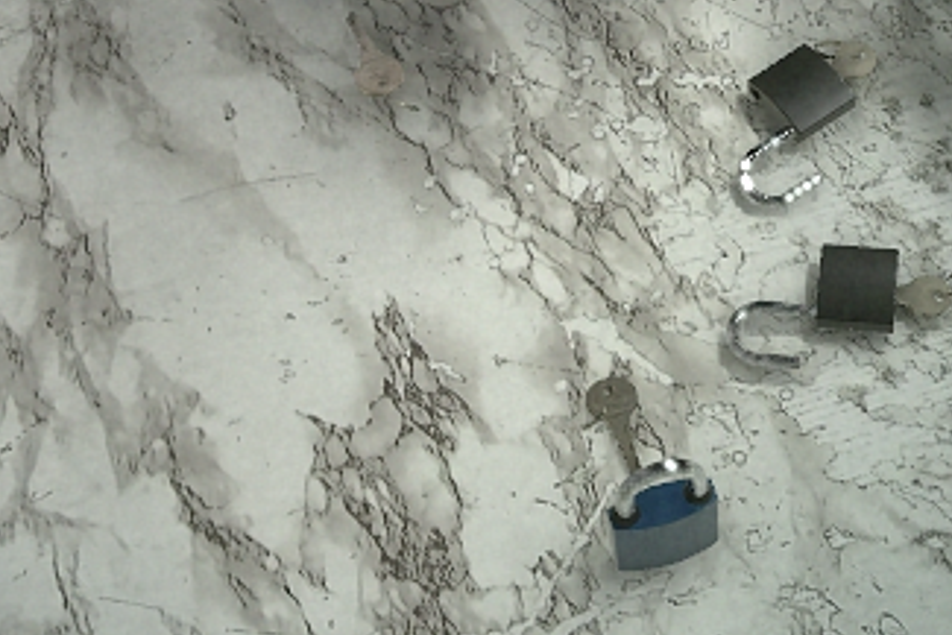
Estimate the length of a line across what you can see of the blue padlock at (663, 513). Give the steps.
Actual size ≈ 3.8 cm
Endpoints: (609, 520), (717, 508)
Size in pixels = √((717 - 609)² + (520 - 508)²) = 109 px
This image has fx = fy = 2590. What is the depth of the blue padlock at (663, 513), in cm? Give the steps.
Distance from the camera = focal length · actual size / size in pixels = 2590 · 3.8 / 109 = 90.3 cm
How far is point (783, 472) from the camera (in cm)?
92.3
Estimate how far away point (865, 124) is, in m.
1.00
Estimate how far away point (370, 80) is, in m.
1.04
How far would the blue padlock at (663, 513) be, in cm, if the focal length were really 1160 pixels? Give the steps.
Distance from the camera = focal length · actual size / size in pixels = 1160 · 3.8 / 109 = 40.4 cm
